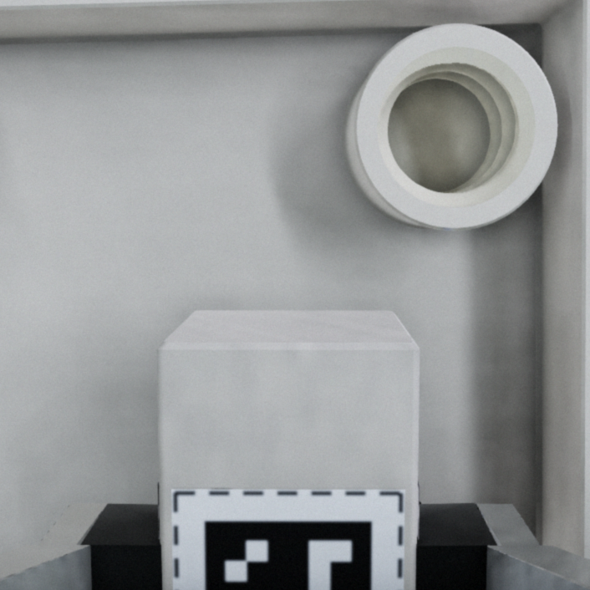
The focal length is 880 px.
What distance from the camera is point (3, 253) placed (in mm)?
167

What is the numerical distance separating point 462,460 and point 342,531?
0.246ft

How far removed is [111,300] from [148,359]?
13mm

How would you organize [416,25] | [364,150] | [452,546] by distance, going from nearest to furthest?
[452,546], [364,150], [416,25]

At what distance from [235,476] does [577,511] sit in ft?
0.244

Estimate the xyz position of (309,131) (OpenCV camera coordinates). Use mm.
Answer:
(3, -30, 164)

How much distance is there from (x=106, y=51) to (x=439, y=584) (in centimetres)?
11.2

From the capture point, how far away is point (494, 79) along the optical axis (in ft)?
0.479

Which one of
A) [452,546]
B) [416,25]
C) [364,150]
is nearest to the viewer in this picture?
[452,546]

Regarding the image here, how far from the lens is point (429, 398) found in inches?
6.67

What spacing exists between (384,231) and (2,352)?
7.6 centimetres

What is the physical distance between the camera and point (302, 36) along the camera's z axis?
16.2 cm

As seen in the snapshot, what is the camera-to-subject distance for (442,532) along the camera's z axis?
0.105 meters

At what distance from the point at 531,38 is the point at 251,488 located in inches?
4.10

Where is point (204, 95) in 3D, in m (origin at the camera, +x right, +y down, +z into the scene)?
(-0.017, -0.037, 0.163)

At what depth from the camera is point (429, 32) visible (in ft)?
0.450

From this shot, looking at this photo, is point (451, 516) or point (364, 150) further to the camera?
point (364, 150)

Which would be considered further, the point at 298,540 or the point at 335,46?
the point at 335,46

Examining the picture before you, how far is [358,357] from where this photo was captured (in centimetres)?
9.9

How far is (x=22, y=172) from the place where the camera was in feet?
0.541

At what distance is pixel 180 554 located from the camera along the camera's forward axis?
0.334 ft

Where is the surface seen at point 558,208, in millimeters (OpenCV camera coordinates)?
(46, -15, 153)

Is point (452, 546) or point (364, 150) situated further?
point (364, 150)
